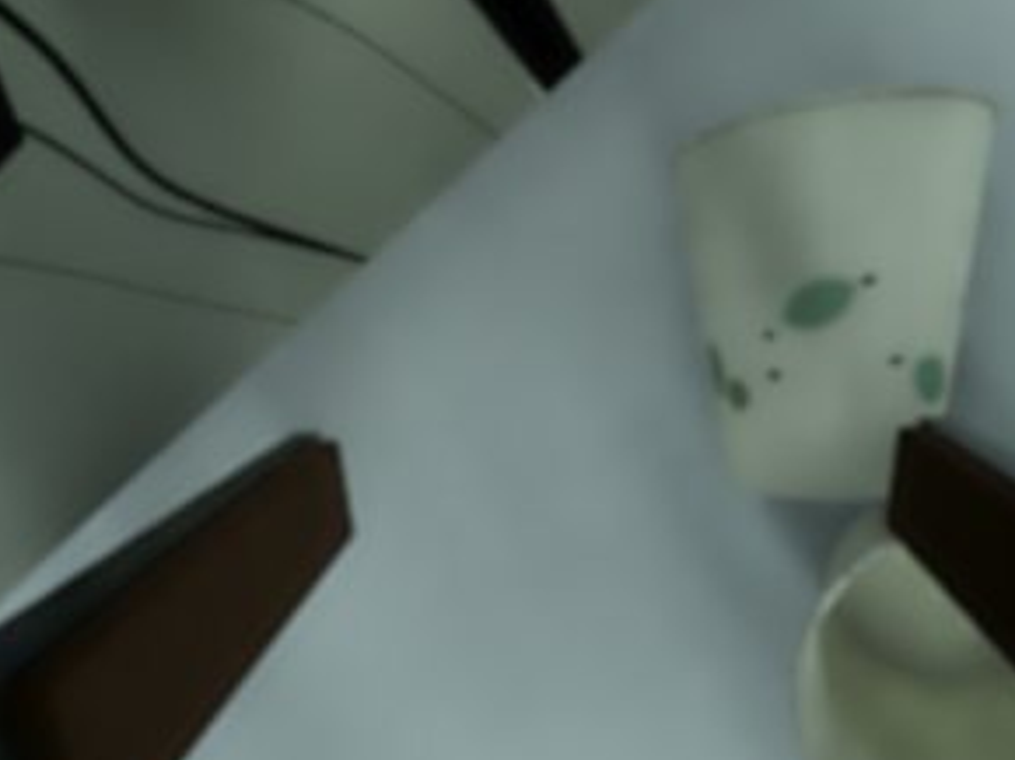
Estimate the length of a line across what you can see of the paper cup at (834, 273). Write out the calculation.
Physical size ≈ 8.4 cm
Opposite edges: (834, 91), (834, 500)
Apparent size = 500 - 91 = 409 px
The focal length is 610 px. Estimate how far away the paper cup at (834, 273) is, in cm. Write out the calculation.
Depth = focal length * physical size / apparent size = 610 * 8.4 / 409 = 12.5 cm
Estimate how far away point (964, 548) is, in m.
0.065
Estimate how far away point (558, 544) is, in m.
0.217
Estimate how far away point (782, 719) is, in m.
0.193
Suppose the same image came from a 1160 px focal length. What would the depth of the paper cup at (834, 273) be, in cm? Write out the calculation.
Depth = focal length * physical size / apparent size = 1160 * 8.4 / 409 = 23.8 cm
